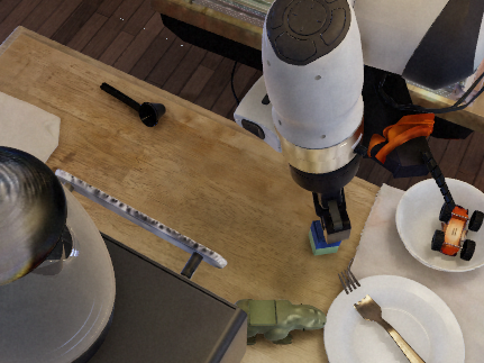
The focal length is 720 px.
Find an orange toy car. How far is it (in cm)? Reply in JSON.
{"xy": [445, 239], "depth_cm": 94.5}
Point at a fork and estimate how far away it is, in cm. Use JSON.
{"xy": [371, 315], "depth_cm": 88.8}
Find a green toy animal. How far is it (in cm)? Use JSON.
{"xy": [279, 320], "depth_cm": 83.9}
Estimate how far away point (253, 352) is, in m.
0.876
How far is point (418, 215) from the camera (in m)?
0.974
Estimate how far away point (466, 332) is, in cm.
90.4
